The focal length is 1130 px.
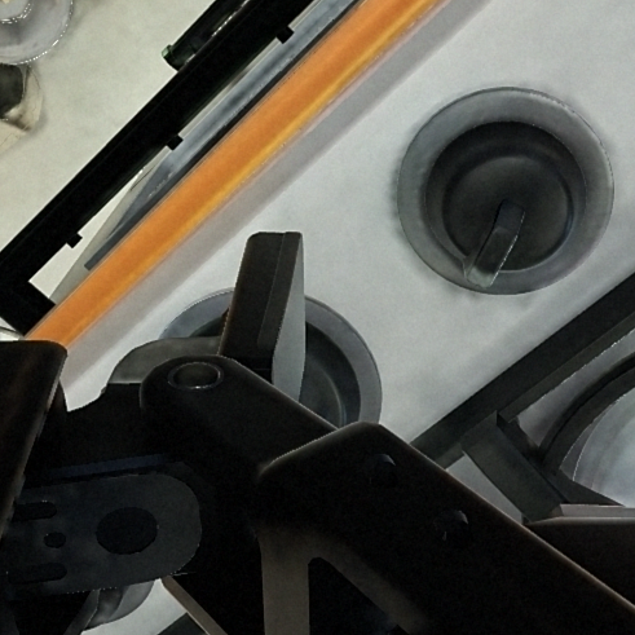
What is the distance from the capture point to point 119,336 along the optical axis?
288 mm

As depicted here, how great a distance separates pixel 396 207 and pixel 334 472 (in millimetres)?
175

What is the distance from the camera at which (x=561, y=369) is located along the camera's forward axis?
0.866 feet

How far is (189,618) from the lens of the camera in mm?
322

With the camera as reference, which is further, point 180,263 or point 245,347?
point 180,263

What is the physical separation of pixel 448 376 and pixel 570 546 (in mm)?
187

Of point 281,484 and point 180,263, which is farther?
point 180,263

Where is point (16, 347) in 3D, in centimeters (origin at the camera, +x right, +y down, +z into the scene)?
(-3.0, 0.3, 11.4)

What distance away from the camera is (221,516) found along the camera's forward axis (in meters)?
0.120

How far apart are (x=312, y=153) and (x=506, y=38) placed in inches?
2.02

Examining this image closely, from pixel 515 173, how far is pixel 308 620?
0.522 ft

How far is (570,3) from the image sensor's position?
23.9 cm

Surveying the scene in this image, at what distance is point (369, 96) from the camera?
0.836 ft

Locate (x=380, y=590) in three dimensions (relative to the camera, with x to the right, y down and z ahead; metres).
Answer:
(0.005, 0.021, 0.088)

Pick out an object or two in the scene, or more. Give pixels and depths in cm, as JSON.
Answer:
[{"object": "stove knob", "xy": [494, 168], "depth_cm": 24.2}]

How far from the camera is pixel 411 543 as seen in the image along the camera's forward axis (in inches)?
3.43

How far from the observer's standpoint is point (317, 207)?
26.7 cm

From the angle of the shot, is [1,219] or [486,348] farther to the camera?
[1,219]
